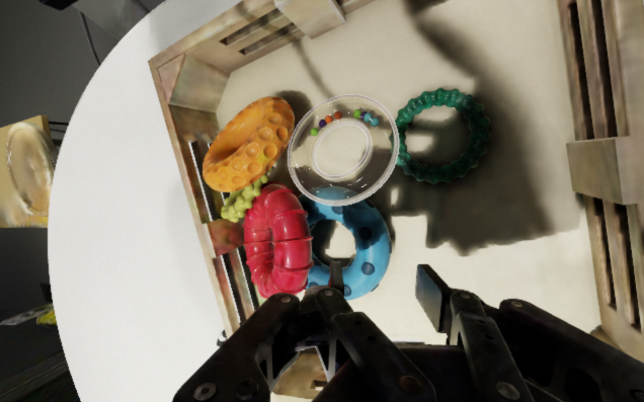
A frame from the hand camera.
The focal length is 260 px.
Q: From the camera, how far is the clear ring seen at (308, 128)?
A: approximately 19.9 centimetres
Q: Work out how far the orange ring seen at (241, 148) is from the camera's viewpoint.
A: approximately 18.2 centimetres
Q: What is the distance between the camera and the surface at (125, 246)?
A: approximately 36.3 centimetres
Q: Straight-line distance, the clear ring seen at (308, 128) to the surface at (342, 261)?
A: approximately 11.8 centimetres
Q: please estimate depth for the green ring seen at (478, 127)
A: approximately 17.0 centimetres
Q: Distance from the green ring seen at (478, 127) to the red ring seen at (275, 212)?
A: approximately 14.5 centimetres
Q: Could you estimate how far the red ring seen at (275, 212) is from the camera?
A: approximately 18.6 centimetres
